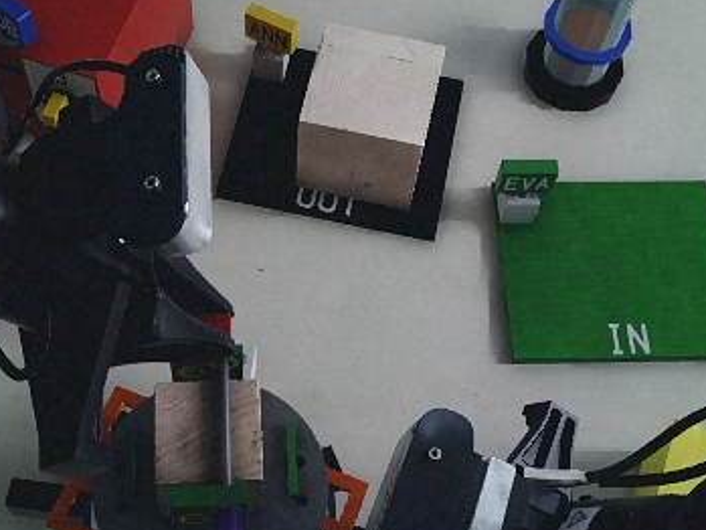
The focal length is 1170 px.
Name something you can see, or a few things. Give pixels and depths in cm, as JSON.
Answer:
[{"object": "large pale wooden cube", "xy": [383, 87], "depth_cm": 73.6}, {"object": "rod", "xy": [223, 442], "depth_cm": 52.8}, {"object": "flask", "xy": [563, 49], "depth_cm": 80.3}]

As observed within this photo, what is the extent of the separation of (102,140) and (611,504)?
0.783ft

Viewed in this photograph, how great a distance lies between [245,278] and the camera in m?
0.764

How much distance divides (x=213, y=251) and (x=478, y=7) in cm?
28.7

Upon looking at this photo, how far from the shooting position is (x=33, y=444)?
0.701 metres

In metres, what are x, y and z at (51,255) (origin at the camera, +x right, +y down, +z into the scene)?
(-0.107, -0.003, 0.415)

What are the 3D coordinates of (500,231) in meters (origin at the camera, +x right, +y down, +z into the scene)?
(0.099, -0.022, 0.784)

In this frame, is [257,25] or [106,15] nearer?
[106,15]

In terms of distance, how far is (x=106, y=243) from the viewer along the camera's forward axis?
1.438 feet

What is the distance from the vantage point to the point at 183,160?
0.401 m

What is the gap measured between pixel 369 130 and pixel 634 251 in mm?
202

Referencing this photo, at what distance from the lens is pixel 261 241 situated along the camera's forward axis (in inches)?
30.61

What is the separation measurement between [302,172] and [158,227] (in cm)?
38.7

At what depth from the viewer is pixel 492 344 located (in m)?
0.754

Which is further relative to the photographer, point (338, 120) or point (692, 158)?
point (692, 158)

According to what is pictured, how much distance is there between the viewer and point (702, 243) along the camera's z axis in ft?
2.595

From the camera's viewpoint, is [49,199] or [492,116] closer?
[49,199]

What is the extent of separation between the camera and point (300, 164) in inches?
30.10
